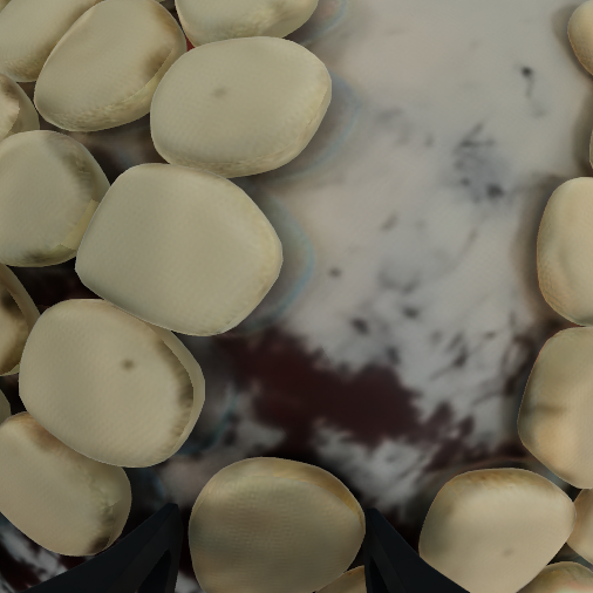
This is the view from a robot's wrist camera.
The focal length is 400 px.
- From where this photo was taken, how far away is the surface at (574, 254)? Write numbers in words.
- ten centimetres
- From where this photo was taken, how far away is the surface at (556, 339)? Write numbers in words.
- eleven centimetres
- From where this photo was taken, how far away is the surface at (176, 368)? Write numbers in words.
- ten centimetres
